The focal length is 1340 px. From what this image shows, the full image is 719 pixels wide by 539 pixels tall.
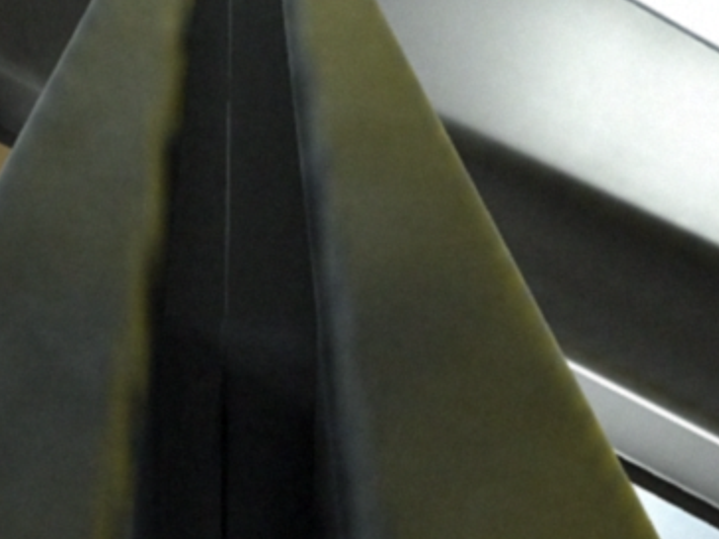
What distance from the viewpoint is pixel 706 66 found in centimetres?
30.8

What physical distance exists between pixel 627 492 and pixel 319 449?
1.1 centimetres

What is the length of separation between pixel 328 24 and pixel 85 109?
0.053ft

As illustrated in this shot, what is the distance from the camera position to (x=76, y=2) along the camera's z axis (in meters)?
0.341

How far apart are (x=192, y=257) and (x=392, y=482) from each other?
0.050 feet

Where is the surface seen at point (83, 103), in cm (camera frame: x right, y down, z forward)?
(-1.1, -0.7, 5.5)

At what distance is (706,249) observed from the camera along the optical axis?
31.6 centimetres

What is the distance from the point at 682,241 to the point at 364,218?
281 mm

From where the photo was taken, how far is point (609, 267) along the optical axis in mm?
304

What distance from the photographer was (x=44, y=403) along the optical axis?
0.035m

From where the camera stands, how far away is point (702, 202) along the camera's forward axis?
315 mm

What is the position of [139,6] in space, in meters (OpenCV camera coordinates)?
(-0.011, -0.013, 0.068)

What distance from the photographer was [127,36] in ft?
0.208

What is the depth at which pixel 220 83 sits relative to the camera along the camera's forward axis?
0.201 feet

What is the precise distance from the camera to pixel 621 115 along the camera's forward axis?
1.043 ft

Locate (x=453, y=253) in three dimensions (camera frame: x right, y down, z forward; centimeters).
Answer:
(0.3, -0.1, 4.4)
